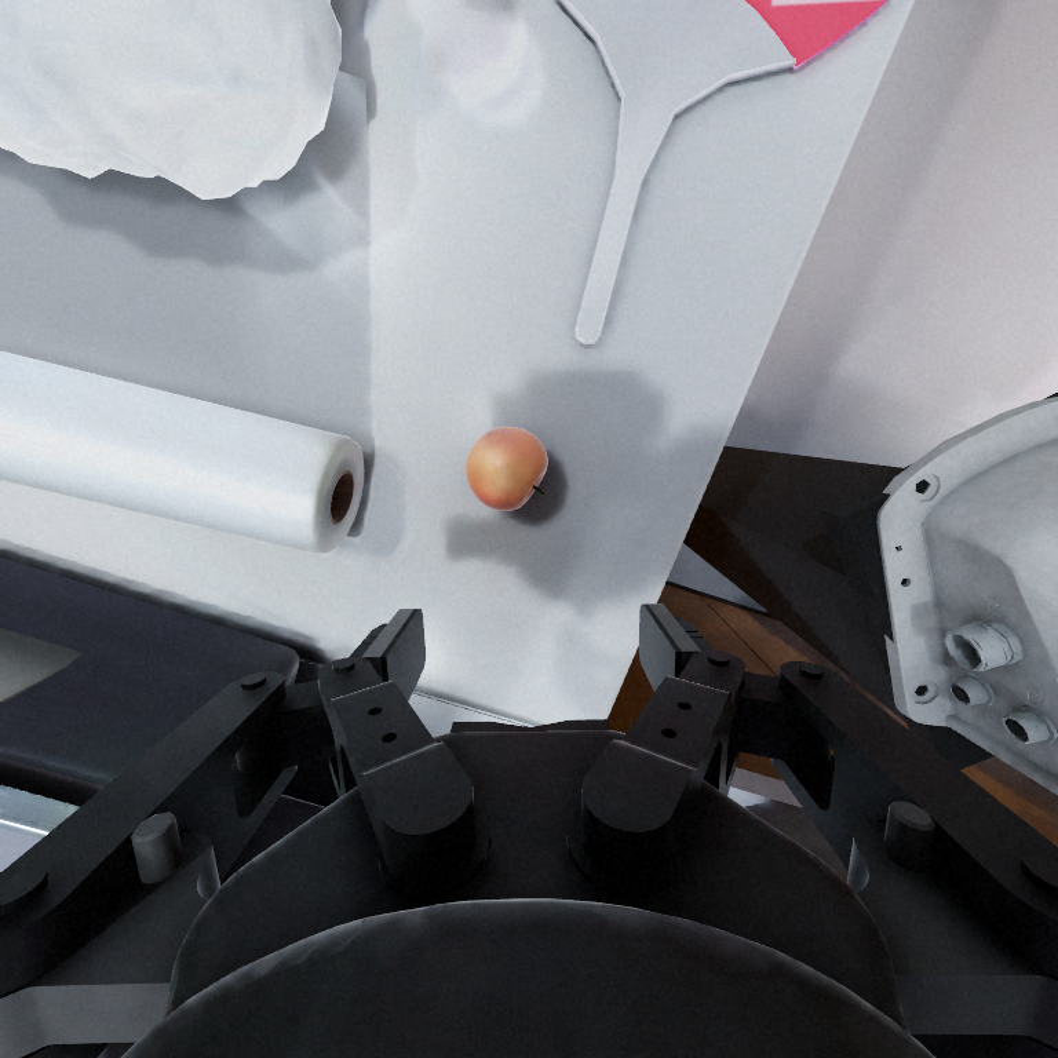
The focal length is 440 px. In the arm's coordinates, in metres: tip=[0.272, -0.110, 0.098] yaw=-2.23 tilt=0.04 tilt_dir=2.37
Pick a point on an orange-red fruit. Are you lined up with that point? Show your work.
Orange-red fruit: pixel (514, 466)
Going straight down, the gripper lands at: (532, 535)
Offset right in the image ≈ -0.008 m
Offset up in the image ≈ 0.049 m
Image right, in the arm's axes = (cos(yaw), sin(yaw)) = (cos(-2.23), sin(-2.23)) = (-0.612, -0.790)
Image up, in the arm's axes = (-sin(yaw), cos(yaw)) = (0.790, -0.612)
Move = offset right × image right + offset up × image up = -0.008 × (-0.612, -0.790) + 0.049 × (0.790, -0.612) = (0.044, -0.024) m
New position = tip + move = (0.272, -0.110) + (0.044, -0.024) = (0.316, -0.134) m
Length of the move = √(0.044² + (-0.024)²) = 0.050 m
Lined up (within 0.02 m)? 0.050 ≥ 0.02, so no
